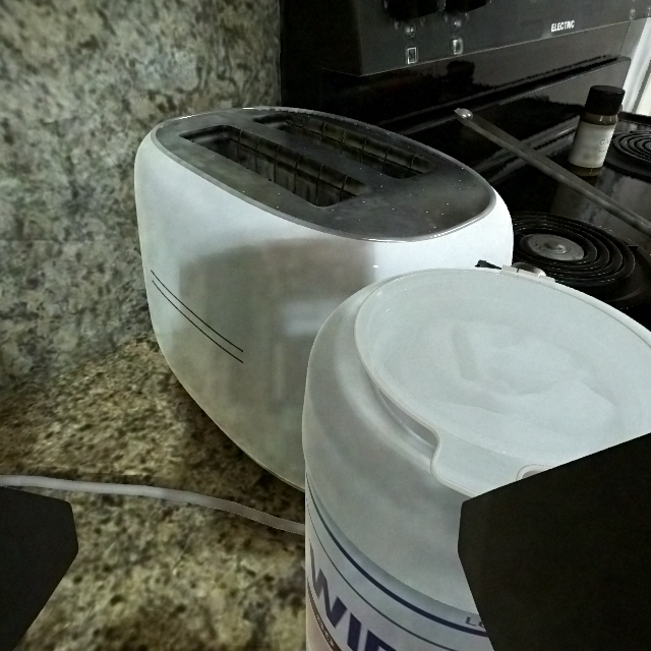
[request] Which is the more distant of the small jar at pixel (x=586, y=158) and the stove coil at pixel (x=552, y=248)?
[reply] Of the small jar at pixel (x=586, y=158) and the stove coil at pixel (x=552, y=248), the more remote from the camera is the small jar.
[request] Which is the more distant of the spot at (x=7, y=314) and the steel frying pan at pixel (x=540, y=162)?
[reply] Of the spot at (x=7, y=314) and the steel frying pan at pixel (x=540, y=162), the more remote from the camera is the steel frying pan at pixel (x=540, y=162).
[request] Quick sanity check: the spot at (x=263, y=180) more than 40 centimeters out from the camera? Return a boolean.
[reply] False
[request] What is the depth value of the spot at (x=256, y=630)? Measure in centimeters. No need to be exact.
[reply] The spot at (x=256, y=630) appears at a camera distance of 28 centimeters.
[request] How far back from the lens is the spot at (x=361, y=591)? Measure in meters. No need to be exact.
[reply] Along the camera's viewing axis, the spot at (x=361, y=591) is 0.13 meters out.
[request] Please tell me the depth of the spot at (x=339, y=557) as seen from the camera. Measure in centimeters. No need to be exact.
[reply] The estimated depth of the spot at (x=339, y=557) from the camera is 14 centimeters.
